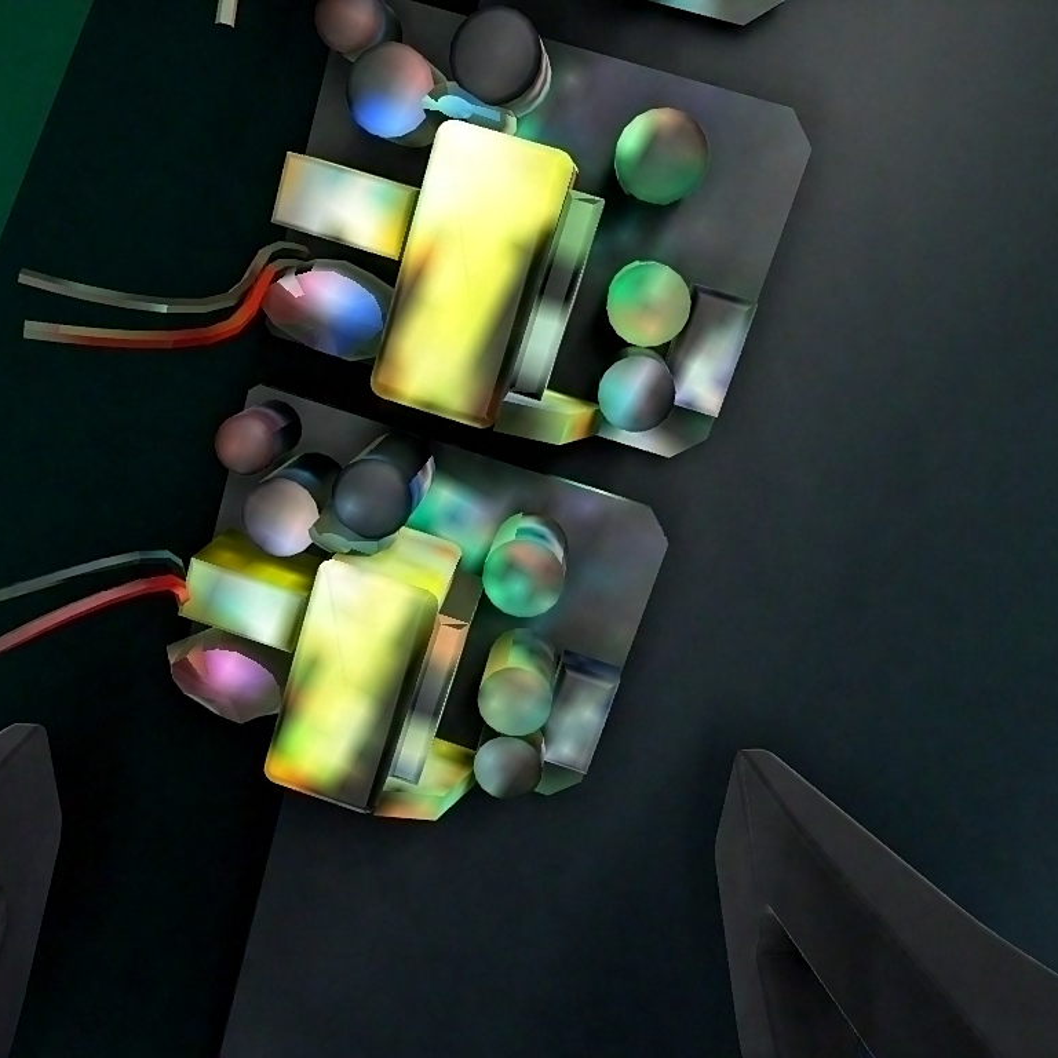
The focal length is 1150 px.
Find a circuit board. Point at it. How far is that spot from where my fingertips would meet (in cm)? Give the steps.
Where the fingertips would meet: pixel (390, 784), depth: about 11.2 cm
Circuit board: pixel (437, 652), depth: about 11.2 cm
Ahead = object depth - fingertip depth = 11.2 - 11.2 = 0.0 cm
Right of the fingertips: about 0.5 cm
Down from the fingertips: about -1.3 cm
Straight-line distance = sqrt(ahead^2 + right^2 + down^2) = sqrt(0.0^2 + 0.5^2 + (-1.3)^2) = 1.4 cm
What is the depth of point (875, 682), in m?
0.125
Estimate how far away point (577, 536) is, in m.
0.123
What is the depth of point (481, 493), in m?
0.123
